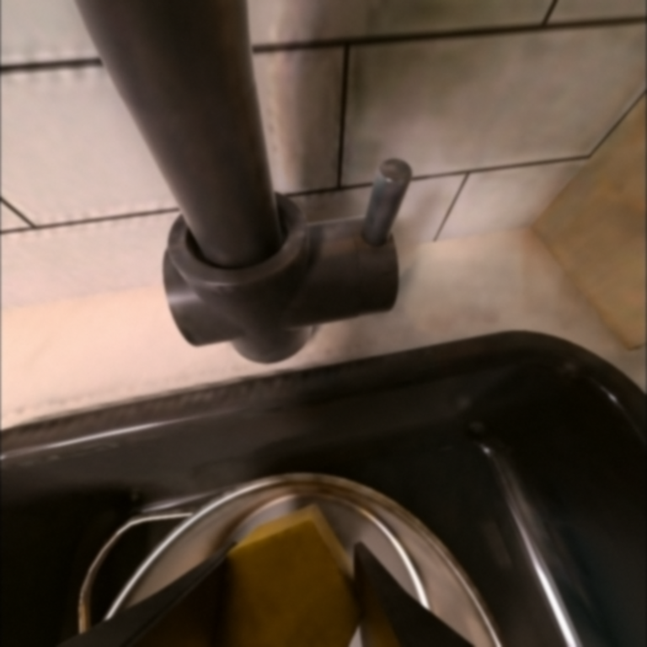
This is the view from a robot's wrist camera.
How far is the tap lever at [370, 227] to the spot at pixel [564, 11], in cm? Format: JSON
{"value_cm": 6.8}
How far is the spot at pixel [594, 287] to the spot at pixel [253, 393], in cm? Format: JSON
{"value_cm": 14.2}
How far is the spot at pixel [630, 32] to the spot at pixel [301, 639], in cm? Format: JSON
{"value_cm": 18.0}
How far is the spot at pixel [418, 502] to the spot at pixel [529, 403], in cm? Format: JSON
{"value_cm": 7.0}
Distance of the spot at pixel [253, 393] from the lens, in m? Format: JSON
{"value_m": 0.092}
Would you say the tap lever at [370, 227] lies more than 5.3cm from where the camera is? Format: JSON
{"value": true}
